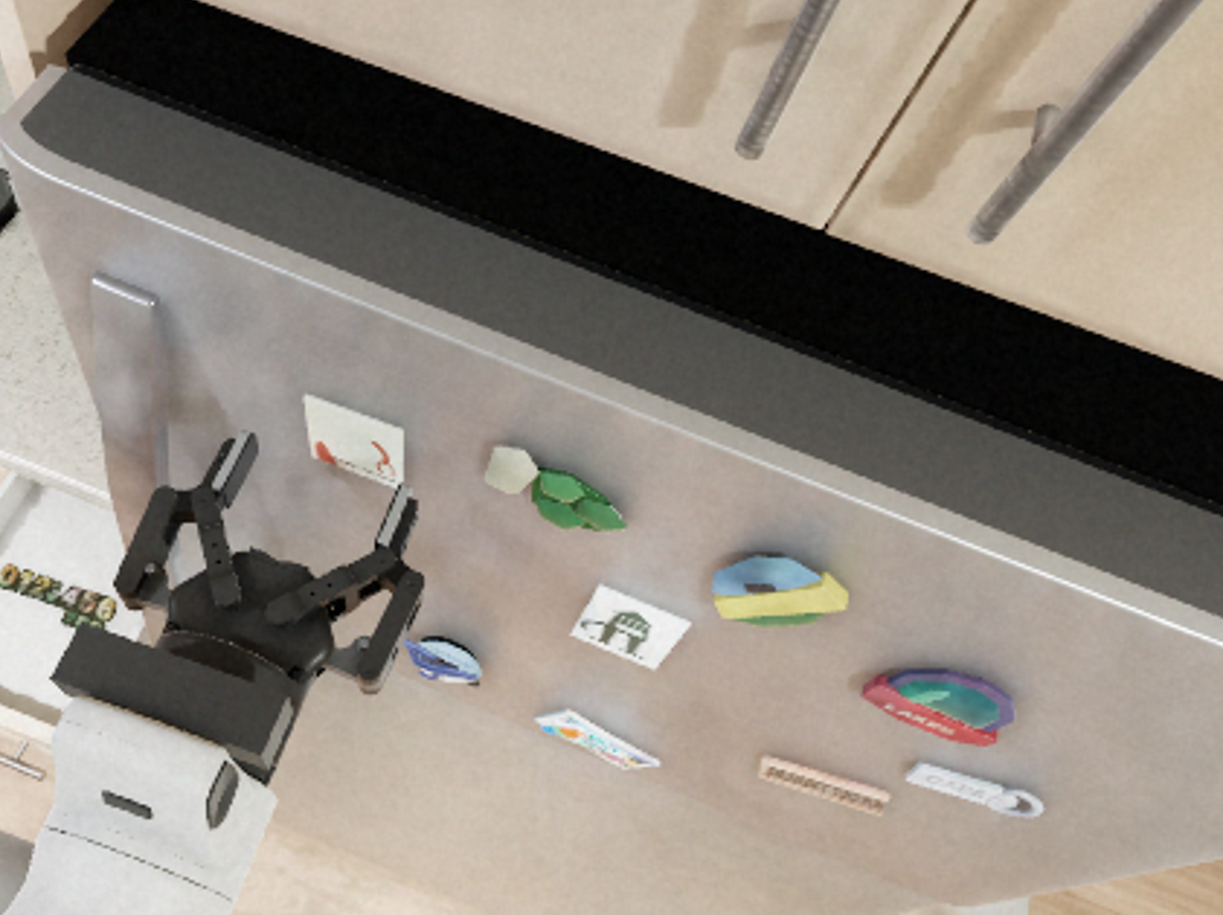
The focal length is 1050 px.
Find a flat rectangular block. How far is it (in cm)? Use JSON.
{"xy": [338, 437], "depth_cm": 56.3}
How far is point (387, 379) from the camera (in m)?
0.505
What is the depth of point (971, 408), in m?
0.484
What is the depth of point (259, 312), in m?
0.499
